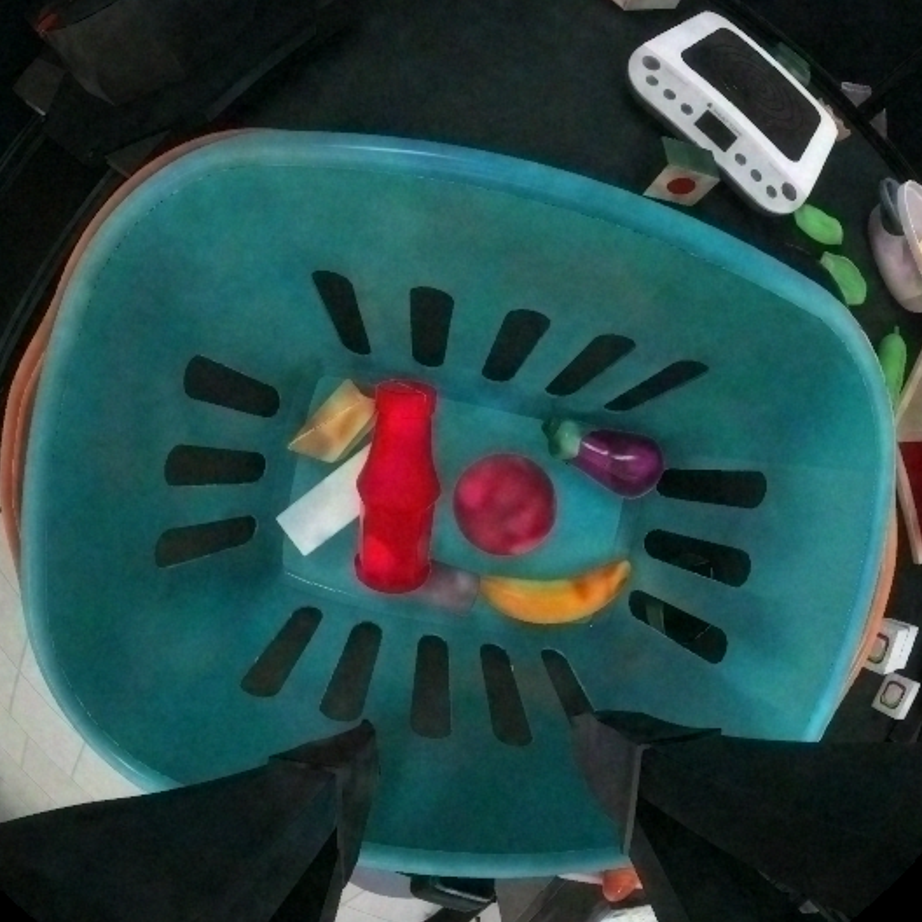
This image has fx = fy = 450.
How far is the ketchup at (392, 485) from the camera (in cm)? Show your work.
Actual size ≈ 2.9 cm
Endpoints: (356, 485), (441, 487)
Apparent size = √((441 - 356)² + (487 - 485)²) = 85 px
Depth = focal length · actual size / apparent size = 450 · 2.9 / 85 = 15.4 cm
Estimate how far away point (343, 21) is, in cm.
20.8
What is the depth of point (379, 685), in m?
0.149
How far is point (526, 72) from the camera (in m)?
0.233
